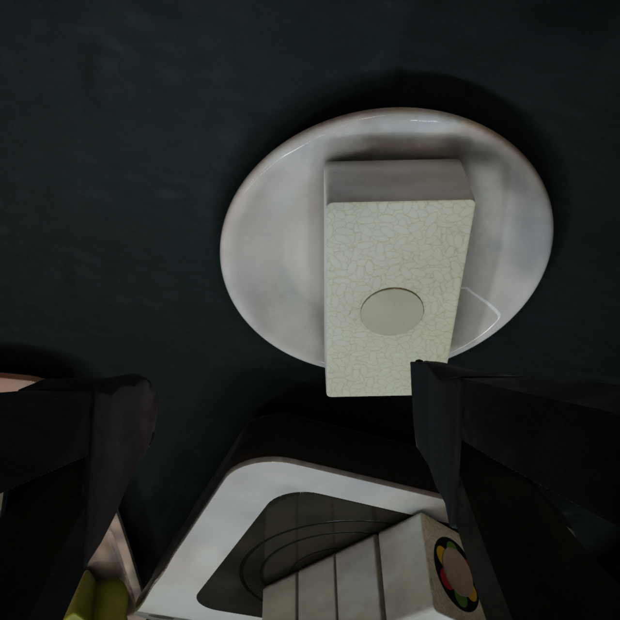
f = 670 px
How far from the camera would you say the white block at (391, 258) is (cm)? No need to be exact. The white block at (391, 258) sits about 18 cm away.
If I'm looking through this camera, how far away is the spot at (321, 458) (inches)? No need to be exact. Around 9 in.
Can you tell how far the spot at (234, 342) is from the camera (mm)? It's roughly 241 mm from the lens.
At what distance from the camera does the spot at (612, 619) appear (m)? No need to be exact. Maybe 0.08 m.
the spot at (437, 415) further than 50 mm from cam Yep
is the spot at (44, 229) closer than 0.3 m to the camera Yep
